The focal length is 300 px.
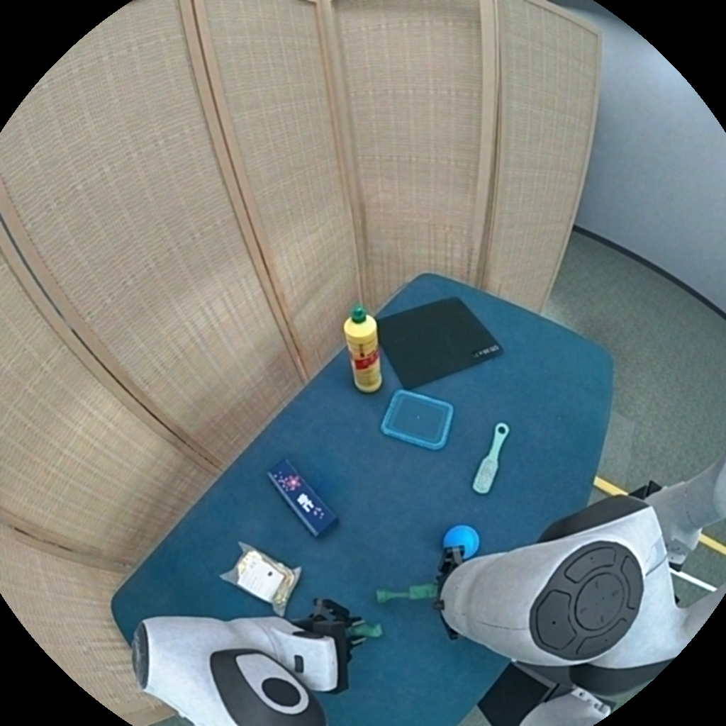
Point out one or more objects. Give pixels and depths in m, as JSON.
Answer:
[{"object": "yellow bottle", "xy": [359, 336], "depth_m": 0.540}, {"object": "blue-rimmed plastic lid", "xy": [407, 408], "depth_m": 0.641}, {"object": "packaged food", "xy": [279, 585], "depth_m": 0.383}, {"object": "dark blue box", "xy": [297, 487], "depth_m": 0.517}]

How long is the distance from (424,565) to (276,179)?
96.1 cm

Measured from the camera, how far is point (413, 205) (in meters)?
0.942

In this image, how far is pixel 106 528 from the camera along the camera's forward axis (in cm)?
51.5

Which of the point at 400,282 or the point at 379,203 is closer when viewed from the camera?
the point at 379,203

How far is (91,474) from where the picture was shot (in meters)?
0.479

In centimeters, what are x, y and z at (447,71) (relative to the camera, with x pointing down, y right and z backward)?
(-83.9, 24.2, -53.4)

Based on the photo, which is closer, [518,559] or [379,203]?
[518,559]

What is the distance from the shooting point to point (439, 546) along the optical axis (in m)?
0.455

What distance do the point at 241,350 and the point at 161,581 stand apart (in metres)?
0.660

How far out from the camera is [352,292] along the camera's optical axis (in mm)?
1278

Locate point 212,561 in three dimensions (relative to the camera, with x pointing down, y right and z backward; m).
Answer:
(0.400, -0.304, -0.451)

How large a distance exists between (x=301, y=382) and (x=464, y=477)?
76.2 centimetres

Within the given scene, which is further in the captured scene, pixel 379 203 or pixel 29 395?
pixel 379 203

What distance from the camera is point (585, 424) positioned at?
56.1 cm

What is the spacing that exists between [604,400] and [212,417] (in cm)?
112.3

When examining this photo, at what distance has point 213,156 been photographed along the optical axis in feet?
1.606

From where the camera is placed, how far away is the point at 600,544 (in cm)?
10.0
